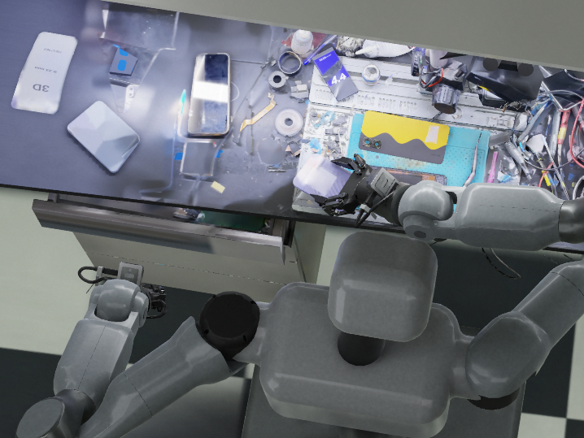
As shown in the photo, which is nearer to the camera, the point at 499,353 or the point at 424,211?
the point at 499,353

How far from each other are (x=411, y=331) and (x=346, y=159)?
85.8cm

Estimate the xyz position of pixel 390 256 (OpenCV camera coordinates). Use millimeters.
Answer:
(143, 55, 3206)

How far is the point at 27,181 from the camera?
4.140m

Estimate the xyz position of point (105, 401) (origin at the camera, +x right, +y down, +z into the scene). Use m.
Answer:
(-0.299, 0.291, 3.516)

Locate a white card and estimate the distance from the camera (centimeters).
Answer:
(28, 94), 418.3 centimeters

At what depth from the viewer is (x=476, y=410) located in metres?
4.583

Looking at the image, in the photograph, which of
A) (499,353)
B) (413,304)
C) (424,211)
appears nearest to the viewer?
(413,304)

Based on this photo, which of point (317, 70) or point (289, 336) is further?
point (317, 70)

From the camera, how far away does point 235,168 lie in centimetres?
412.2

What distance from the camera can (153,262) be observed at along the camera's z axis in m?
4.723

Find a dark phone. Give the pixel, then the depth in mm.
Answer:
(216, 108), 4141 mm

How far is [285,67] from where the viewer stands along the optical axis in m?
4.167

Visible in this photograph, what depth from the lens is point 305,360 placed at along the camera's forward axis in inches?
137.54

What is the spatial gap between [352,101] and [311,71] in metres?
0.104

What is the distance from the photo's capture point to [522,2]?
3701mm

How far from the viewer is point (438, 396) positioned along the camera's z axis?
3477 mm

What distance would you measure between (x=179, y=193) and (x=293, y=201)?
0.706 ft

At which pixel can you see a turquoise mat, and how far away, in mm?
[456,147], 4095 mm

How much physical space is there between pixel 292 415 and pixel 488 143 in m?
0.746
